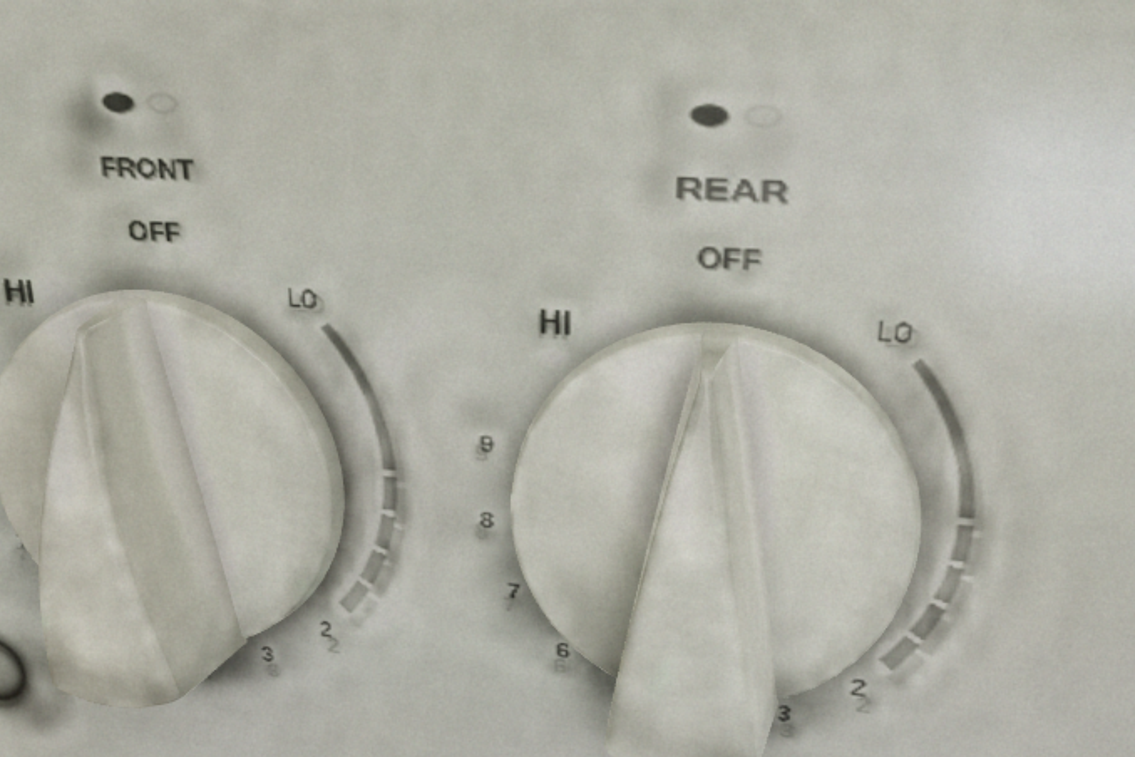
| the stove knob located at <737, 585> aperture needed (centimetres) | 4.9 |
